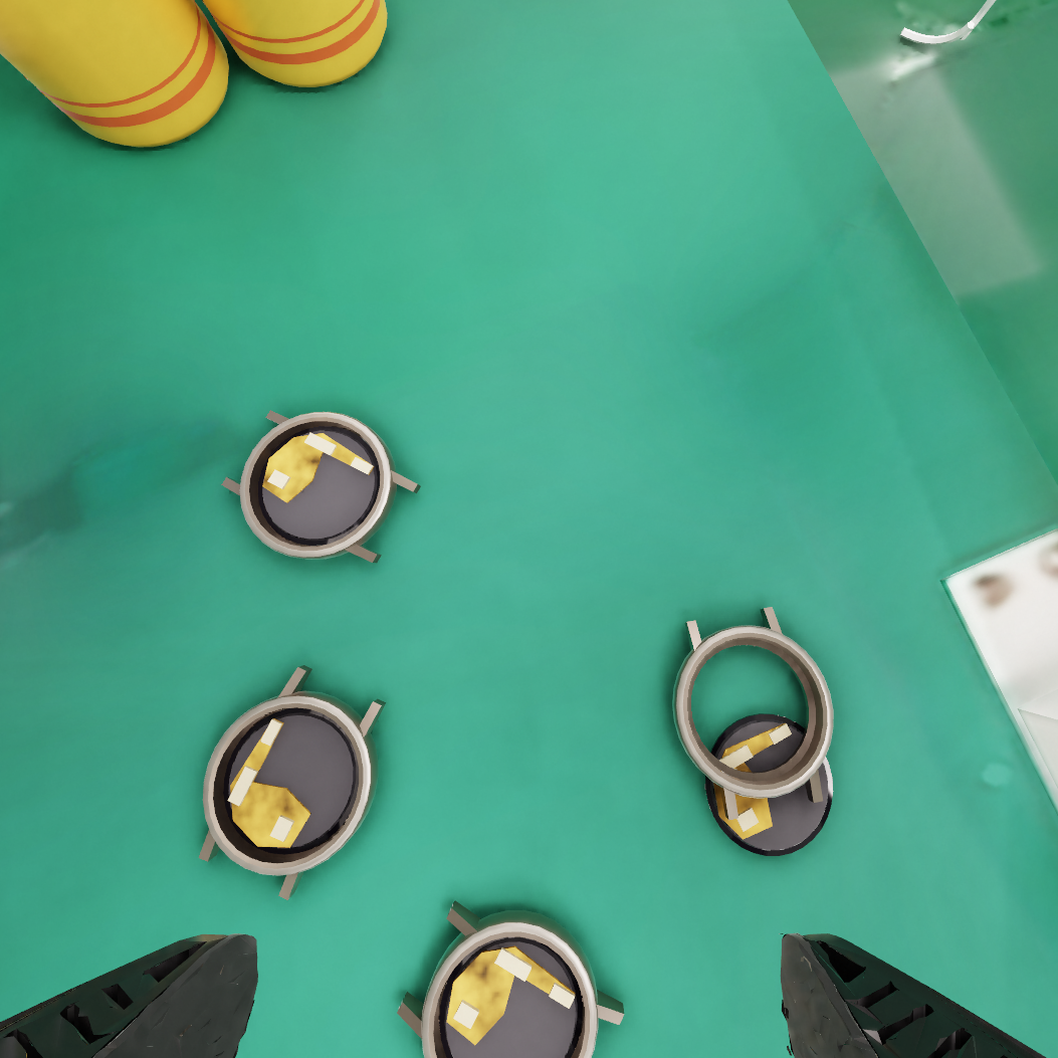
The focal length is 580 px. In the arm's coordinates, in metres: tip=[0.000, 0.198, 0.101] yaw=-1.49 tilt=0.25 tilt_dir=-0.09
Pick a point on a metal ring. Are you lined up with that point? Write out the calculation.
Metal ring: at (806, 754)
Where the gripper would land: (554, 721)
Gap right in the picture ≈ 0.071 m
Gap up in the picture ≈ -0.008 m
Picture right, in the arm's axes = (cos(yaw), sin(yaw)) = (cos(-1.49), sin(-1.49)) = (0.081, -0.997)
Picture up, in the arm's axes = (-sin(yaw), cos(yaw)) = (0.997, 0.081)
Move = gap right × picture right + gap up × picture up = 0.071 × (0.081, -0.997) + (-0.008) × (0.997, 0.081) = (-0.002, -0.071) m
Target = tip + move = (0.000, 0.198) + (-0.002, -0.071) = (-0.002, 0.127) m
Length of the move = √((-0.002)² + (-0.071)²) = 0.071 m
Lined up (within 0.02 m)? 0.071 ≥ 0.02, so no
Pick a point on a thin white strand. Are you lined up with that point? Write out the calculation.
Thin white strand: at (964, 32)
Where the gripper would land: (554, 721)
Gap right in the picture ≈ 0.147 m
Gap up in the picture ≈ 0.238 m
Picture right, in the arm's axes = (cos(yaw), sin(yaw)) = (cos(-1.49), sin(-1.49)) = (0.081, -0.997)
Picture up, in the arm's axes = (-sin(yaw), cos(yaw)) = (0.997, 0.081)
Move = gap right × picture right + gap up × picture up = 0.147 × (0.081, -0.997) + 0.238 × (0.997, 0.081) = (0.249, -0.127) m
Target = tip + move = (0.000, 0.198) + (0.249, -0.127) = (0.249, 0.071) m
Length of the move = √(0.249² + (-0.127)²) = 0.280 m
Lined up (within 0.02 m)? 0.280 ≥ 0.02, so no
